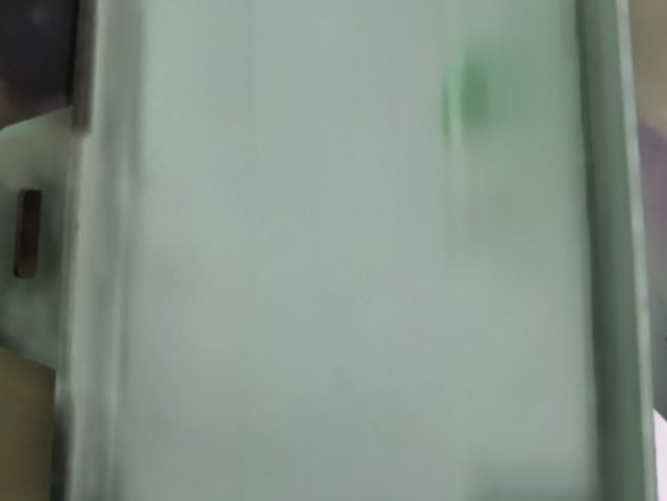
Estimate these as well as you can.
[request] distance camera the spot at pixel <561, 59>
I need it in centimetres. Spell it out.
[reply] twelve centimetres
[request] How far apart, point to point, are the spot at pixel <364, 12> and the spot at pixel <144, 105>? I need it in centimetres. Spell it out.
[reply] four centimetres
[request] Kindly provide the distance between the spot at pixel <182, 213> and the spot at pixel <561, 59>. I need it in centimetres. Spell it out.
[reply] six centimetres
[request] Give me the range from the camera to the spot at pixel <285, 2>. I need it in centimetres. Spell it out.
[reply] twelve centimetres
[request] What's the distance from my viewpoint to the spot at pixel <127, 40>? I need it in centimetres. Spell it out.
[reply] twelve centimetres
